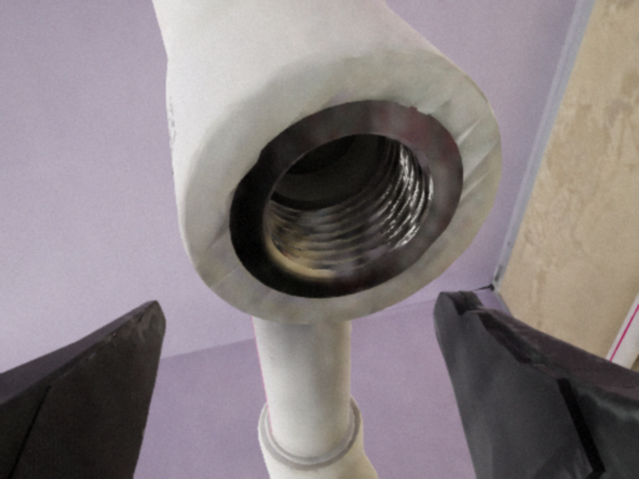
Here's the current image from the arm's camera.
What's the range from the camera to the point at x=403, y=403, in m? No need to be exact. About 0.79 metres.
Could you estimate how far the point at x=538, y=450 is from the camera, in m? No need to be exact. Depth: 0.09 metres.
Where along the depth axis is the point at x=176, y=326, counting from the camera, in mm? Maybe 809 millimetres.
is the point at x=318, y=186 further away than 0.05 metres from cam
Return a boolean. true
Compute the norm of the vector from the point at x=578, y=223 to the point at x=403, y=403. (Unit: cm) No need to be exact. About 36 centimetres.
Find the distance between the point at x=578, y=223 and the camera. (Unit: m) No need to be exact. 0.63 metres from the camera.
